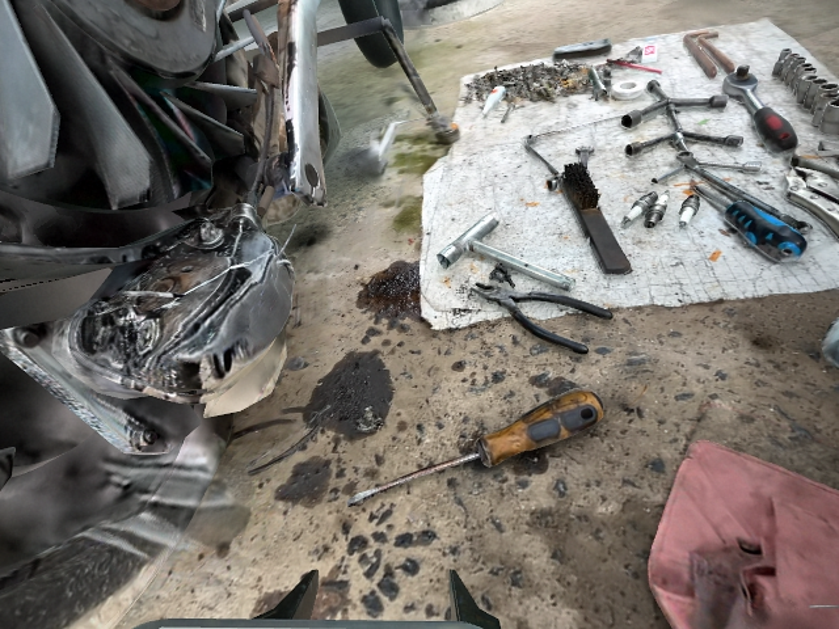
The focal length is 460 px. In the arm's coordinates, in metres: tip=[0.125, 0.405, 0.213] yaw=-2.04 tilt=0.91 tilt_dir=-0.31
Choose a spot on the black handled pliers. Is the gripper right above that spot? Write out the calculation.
Black handled pliers: pixel (509, 303)
Where the gripper would land: below the image
Error right in the image ≈ 0.078 m
Error up in the image ≈ 0.337 m
Image right, in the arm's axes = (cos(yaw), sin(yaw)) = (cos(-2.04), sin(-2.04)) = (-0.452, -0.892)
Image up, in the arm's axes = (-sin(yaw), cos(yaw)) = (0.892, -0.452)
Move = error right × image right + error up × image up = 0.078 × (-0.452, -0.892) + 0.337 × (0.892, -0.452) = (0.265, -0.222) m
Target = tip + move = (0.125, 0.405) + (0.265, -0.222) = (0.390, 0.183) m
Distance to move = √(0.265² + (-0.222)²) = 0.346 m
Lined up (within 0.02 m)? 0.346 ≥ 0.02, so no
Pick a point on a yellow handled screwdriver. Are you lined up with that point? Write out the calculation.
Yellow handled screwdriver: pixel (531, 434)
Where the gripper would land: below the image
Error right in the image ≈ 0.073 m
Error up in the image ≈ 0.158 m
Image right, in the arm's axes = (cos(yaw), sin(yaw)) = (cos(-2.04), sin(-2.04)) = (-0.452, -0.892)
Image up, in the arm's axes = (-sin(yaw), cos(yaw)) = (0.892, -0.452)
Move = error right × image right + error up × image up = 0.073 × (-0.452, -0.892) + 0.158 × (0.892, -0.452) = (0.108, -0.137) m
Target = tip + move = (0.125, 0.405) + (0.108, -0.137) = (0.233, 0.268) m
Distance to move = √(0.108² + (-0.137)²) = 0.174 m
Lined up (within 0.02 m)? 0.174 ≥ 0.02, so no
